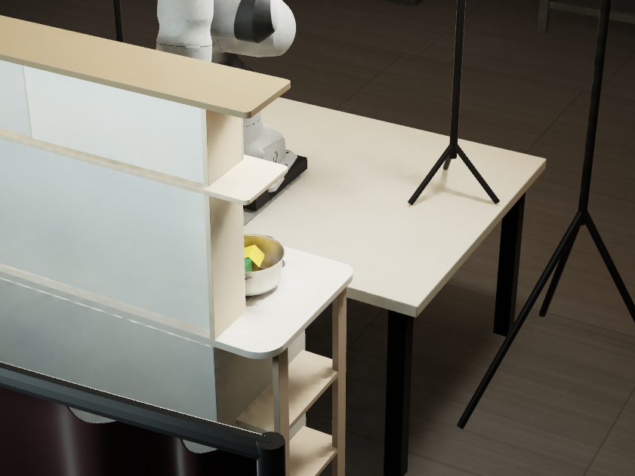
Distance of the surface at (271, 245) from the lens? (Unit: m) Roughly is fine.
Answer: 2.3 meters
How far would I have to move to get from the surface at (239, 268) to the surface at (35, 141) in a straight line? (Unit: m) Roughly is fine.
Answer: 0.4 meters
Between the surface at (82, 475) and the surface at (271, 245), how far is it? (Unit: m) Roughly is fine.
Answer: 1.1 meters
What's nearer the camera in this picture, the surface at (526, 197) or the surface at (427, 327)?
Answer: the surface at (427, 327)
Of the surface at (35, 141) and the surface at (82, 475), which is a longer way from the camera?
Answer: the surface at (35, 141)
How far away does the surface at (226, 397) sit from the point where this was shot? (Unit: m) Roughly is fine.
Answer: 2.2 meters
What's the straight distance from the surface at (427, 327) over to the surface at (526, 197)? (Unit: m) Roughly is fine.
Answer: 0.7 meters
Depth reading at the surface at (239, 268)? (Unit: m) Roughly is fine.
Answer: 2.1 meters
